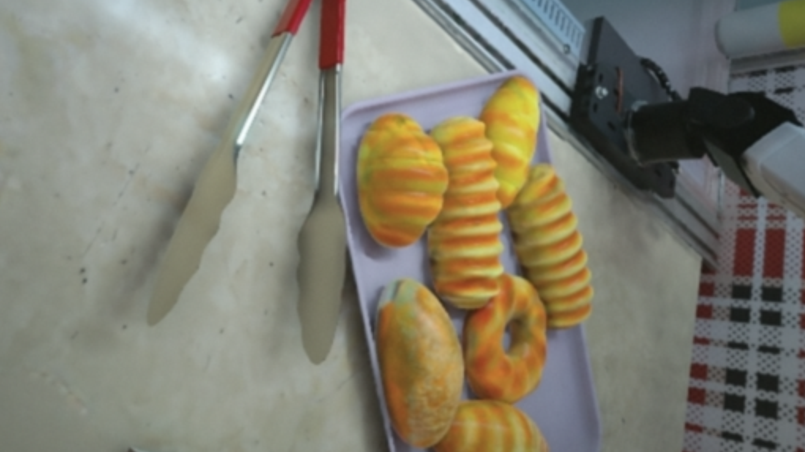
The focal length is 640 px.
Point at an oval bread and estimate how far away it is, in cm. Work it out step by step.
Location: (419, 389)
Endpoints: (403, 278), (436, 442)
Span in pixels = sqrt((436 - 403)**2 + (442 - 278)**2) = 167 px
True span ~ 11.2 cm
Depth = focal length * true span / span in pixels = 640 * 11.2 / 167 = 42.9 cm
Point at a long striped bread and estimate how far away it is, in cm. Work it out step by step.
Location: (569, 302)
Endpoints: (516, 256), (582, 238)
Span in pixels = sqrt((582 - 516)**2 + (256 - 238)**2) = 68 px
True span ~ 5.9 cm
Depth = focal length * true span / span in pixels = 640 * 5.9 / 68 = 55.5 cm
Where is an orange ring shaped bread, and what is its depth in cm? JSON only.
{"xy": [502, 373], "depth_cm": 50.7}
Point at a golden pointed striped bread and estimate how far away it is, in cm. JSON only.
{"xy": [513, 448], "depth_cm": 47.6}
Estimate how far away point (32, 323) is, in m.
0.313
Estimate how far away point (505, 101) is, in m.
0.541
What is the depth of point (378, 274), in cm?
45.9
